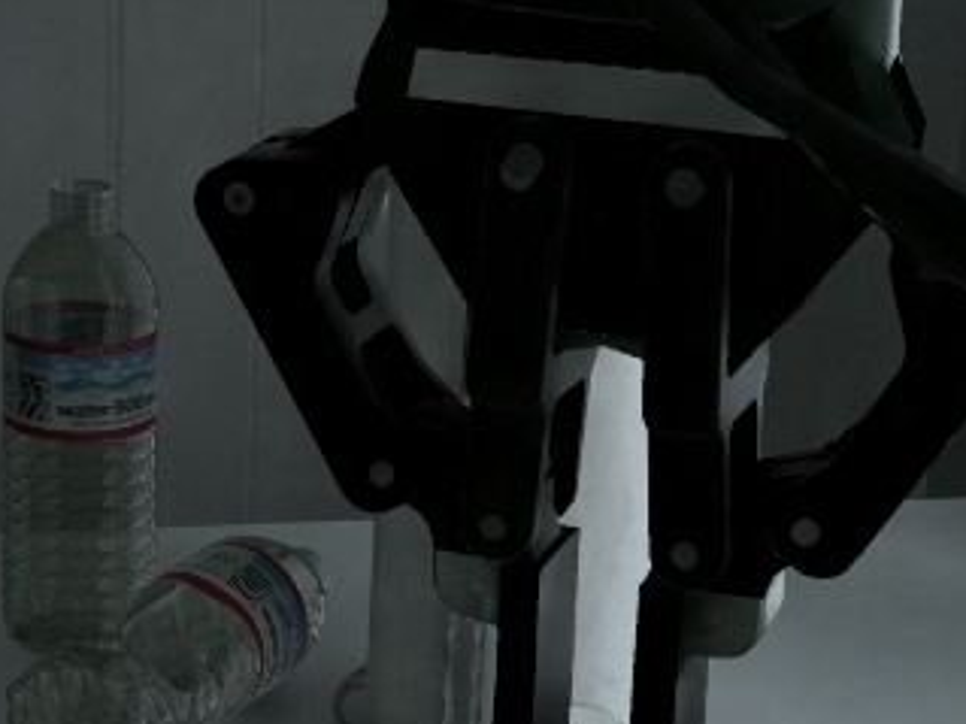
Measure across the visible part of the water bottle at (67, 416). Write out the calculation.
True size ≈ 6.1 cm
Endpoints: (3, 416), (156, 416)
Size in the image = 156 − 3 = 153 px
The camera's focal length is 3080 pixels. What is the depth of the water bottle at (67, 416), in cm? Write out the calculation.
Distance from the camera = focal length × true size / size in the image = 3080 × 6.1 / 153 = 122.8 cm
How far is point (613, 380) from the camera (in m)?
1.106
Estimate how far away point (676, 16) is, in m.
0.322
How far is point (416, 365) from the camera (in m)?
0.490
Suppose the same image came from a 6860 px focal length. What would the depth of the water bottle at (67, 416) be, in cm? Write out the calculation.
Distance from the camera = focal length × true size / size in the image = 6860 × 6.1 / 153 = 273.5 cm
